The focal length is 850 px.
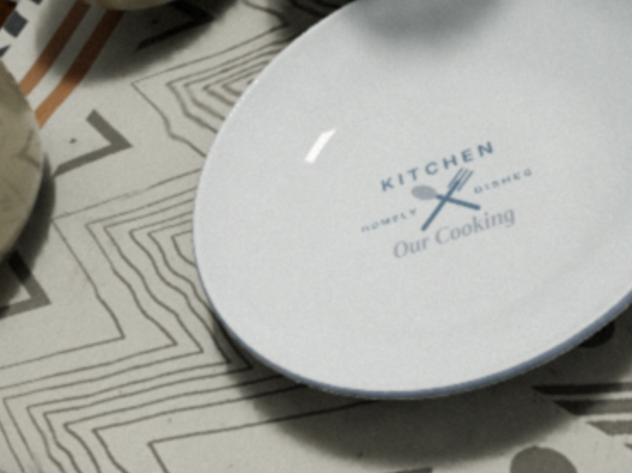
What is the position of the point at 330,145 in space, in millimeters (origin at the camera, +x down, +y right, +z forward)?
(-35, 5, 323)

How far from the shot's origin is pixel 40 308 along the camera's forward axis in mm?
354

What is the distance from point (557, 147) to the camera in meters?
0.28

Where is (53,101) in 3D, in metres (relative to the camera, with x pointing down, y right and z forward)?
(-0.070, -0.136, 0.430)

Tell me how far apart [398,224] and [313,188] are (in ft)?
0.13

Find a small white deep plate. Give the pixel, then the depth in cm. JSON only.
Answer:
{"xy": [378, 171], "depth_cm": 30.8}

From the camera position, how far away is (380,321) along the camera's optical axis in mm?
273

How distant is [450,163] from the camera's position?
297 millimetres

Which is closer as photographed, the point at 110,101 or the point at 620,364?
the point at 620,364

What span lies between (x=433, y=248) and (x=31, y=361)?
16.8 centimetres

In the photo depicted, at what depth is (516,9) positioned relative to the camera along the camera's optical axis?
304 millimetres

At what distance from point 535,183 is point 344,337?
79mm

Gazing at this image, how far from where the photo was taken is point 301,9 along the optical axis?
38.8 centimetres

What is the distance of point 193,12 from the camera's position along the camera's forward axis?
0.42 metres

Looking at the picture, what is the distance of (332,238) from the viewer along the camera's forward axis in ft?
0.99

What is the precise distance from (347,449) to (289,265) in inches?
2.65
